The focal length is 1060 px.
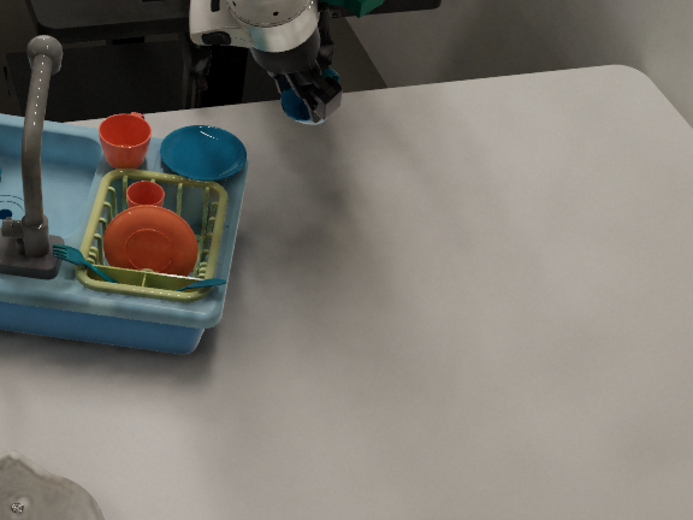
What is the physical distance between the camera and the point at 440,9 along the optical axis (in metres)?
2.343

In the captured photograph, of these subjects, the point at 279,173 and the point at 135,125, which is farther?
the point at 279,173

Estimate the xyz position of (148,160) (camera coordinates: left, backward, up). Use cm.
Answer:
(22.8, -122.9, 11.4)

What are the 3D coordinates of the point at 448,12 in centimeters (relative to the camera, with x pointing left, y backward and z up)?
(-22.3, -231.4, 54.2)

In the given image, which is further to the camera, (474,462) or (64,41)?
(64,41)

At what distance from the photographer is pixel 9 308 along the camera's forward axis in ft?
3.649

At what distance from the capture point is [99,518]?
0.999 meters

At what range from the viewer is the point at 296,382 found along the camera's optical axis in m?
1.170

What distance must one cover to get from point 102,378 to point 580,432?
529mm

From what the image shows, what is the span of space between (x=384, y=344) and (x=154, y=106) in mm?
1114

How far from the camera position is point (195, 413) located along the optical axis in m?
1.121

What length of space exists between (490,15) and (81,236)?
1.257 meters

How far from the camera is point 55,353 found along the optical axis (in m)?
1.147

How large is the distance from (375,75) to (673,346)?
1.555 metres

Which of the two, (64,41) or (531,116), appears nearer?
(64,41)

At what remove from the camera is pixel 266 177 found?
4.570ft

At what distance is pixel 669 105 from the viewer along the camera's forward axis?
1.660 m

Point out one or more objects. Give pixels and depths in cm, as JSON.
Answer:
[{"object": "blue toy fork", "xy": [75, 258], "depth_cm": 108.9}, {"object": "yellow-green dish rack", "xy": [148, 278], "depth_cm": 111.3}, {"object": "large orange cup", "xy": [125, 149], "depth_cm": 117.8}, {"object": "blue plate", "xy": [189, 152], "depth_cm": 124.3}]
